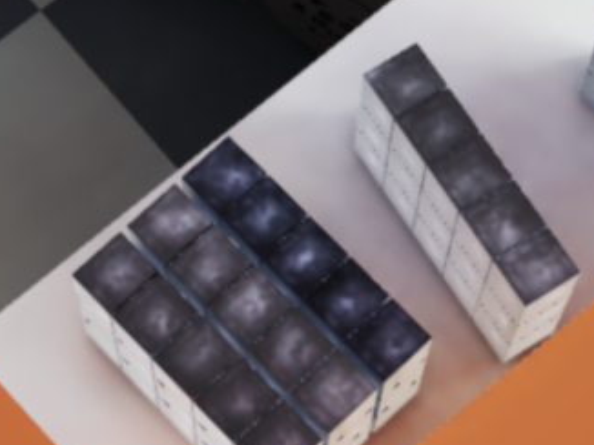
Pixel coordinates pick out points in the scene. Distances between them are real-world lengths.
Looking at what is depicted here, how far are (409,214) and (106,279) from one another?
0.25m

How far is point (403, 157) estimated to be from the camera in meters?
1.54

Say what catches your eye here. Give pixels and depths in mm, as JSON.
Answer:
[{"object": "gridded slab", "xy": [454, 203], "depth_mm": 1486}, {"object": "pack", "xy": [177, 378], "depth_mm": 1446}]

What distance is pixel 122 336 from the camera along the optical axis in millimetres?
1479

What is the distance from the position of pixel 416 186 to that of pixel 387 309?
0.12 metres

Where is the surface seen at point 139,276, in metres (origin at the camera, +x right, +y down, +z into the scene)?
(-0.101, 0.035, 1.467)

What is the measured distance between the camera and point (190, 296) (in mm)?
1476

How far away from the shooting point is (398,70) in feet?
4.97

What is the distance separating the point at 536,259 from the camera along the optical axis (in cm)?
147.5

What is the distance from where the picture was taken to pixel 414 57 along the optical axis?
151.8cm

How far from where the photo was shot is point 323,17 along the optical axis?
7.631ft

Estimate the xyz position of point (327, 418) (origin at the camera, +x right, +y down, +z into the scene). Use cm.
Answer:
(1.9, 12.3, 144.0)

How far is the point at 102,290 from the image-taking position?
1464mm
